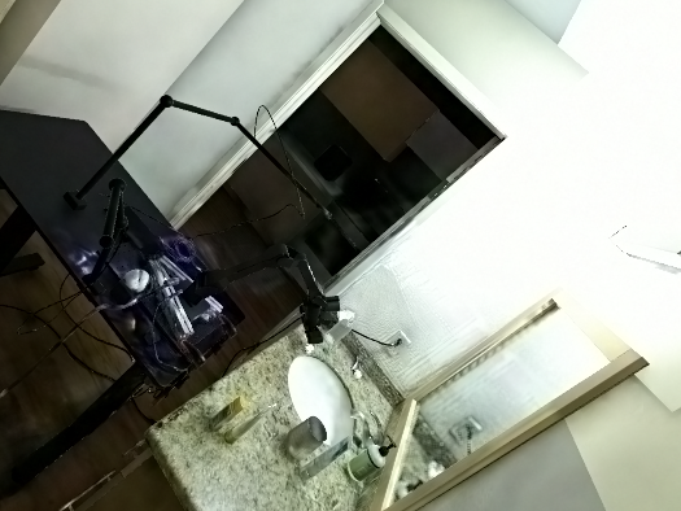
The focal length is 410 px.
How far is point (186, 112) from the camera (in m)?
2.425
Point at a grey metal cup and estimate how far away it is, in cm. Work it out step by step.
Pixel: (315, 431)
Endpoints: (288, 451), (324, 424)
Apparent size = √((324 − 288)² + (451 − 424)²) = 45 px
Real size ≈ 13.0 cm
Distance = focal length × real size / apparent size = 410 × 13.0 / 45 = 118.4 cm
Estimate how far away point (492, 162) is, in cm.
181.2
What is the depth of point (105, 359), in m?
2.000
